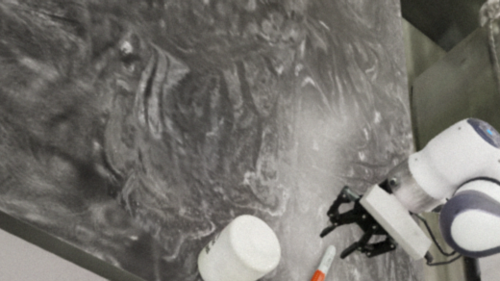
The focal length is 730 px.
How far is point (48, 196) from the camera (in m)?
1.07
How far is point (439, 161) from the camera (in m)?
1.13
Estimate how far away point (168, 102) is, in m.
1.35
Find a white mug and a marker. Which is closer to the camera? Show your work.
White mug: at (253, 244), depth: about 113.0 cm
Marker: at (326, 259), depth: about 137.0 cm
Compare the depths: 113.0 < 137.0
Closer: white mug
